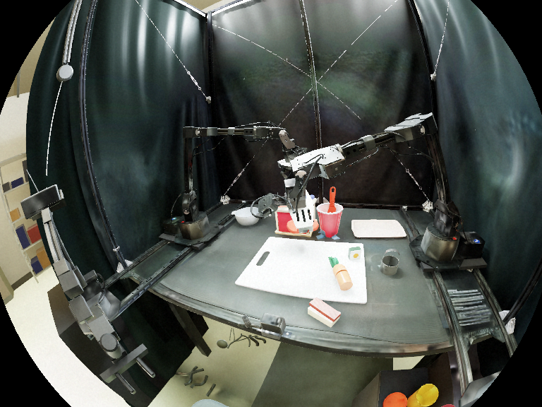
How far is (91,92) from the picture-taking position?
0.40 metres

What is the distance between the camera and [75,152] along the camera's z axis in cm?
39.8

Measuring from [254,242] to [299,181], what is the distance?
39.9 centimetres

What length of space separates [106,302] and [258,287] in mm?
458

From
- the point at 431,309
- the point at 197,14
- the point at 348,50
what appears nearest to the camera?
the point at 431,309

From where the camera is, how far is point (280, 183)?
1070mm

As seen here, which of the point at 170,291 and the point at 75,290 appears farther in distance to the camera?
the point at 170,291

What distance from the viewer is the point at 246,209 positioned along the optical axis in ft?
3.16

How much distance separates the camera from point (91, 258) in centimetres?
47.8

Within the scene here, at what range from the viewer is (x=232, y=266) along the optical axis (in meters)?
0.61

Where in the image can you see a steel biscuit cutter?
(384, 270)

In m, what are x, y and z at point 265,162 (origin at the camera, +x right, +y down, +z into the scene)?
(-0.033, -0.222, 1.058)

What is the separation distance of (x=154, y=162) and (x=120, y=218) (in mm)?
358

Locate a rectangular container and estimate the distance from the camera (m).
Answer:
(365, 225), 0.763 m

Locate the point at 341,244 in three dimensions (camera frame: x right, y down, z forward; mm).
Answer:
(250, 146, 652)

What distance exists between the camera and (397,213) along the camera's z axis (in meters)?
0.82

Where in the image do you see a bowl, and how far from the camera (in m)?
(244, 219), 0.858 m

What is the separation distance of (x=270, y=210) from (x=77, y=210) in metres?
0.65

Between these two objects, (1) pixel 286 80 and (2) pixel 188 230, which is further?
(1) pixel 286 80

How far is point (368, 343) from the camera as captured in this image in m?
0.30
